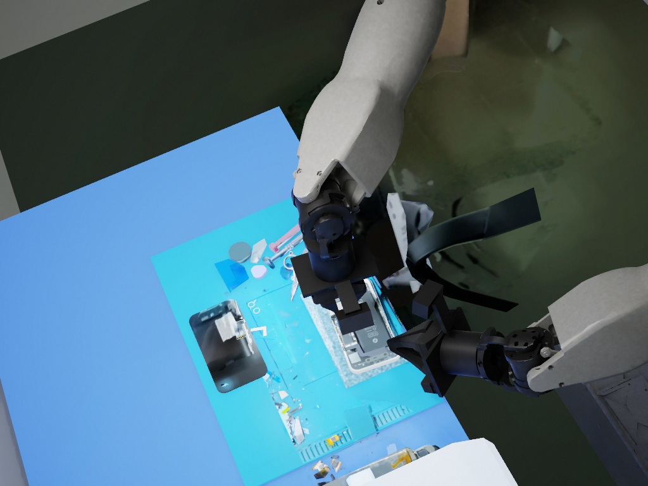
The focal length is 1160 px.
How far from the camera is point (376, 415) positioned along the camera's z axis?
1516mm

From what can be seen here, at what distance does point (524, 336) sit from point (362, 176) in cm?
27.5

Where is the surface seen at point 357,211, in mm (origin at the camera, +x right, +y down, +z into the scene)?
(40, -38, 1390)

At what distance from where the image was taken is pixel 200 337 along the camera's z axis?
1636 millimetres

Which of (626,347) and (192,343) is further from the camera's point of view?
(192,343)

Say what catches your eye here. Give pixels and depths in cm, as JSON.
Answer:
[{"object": "black phone screen", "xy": [227, 352], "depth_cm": 161.4}, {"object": "blue repair mat", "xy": [196, 278], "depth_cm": 170.6}, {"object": "round grey container", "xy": [242, 248], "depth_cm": 171.4}]

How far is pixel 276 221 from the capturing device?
1749 millimetres

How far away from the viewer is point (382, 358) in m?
1.559

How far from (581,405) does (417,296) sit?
851 mm

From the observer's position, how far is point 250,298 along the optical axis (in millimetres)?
1668

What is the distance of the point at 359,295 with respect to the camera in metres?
1.511

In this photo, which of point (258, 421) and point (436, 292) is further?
point (258, 421)

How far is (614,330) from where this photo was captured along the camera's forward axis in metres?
1.343

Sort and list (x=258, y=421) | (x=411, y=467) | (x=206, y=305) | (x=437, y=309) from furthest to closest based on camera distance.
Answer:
(x=206, y=305), (x=258, y=421), (x=437, y=309), (x=411, y=467)

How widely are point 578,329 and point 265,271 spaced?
1.679ft

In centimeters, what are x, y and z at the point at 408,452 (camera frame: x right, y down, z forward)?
(10.4, 25.8, 142.6)

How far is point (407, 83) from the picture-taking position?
1.439 metres

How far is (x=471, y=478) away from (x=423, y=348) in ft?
0.808
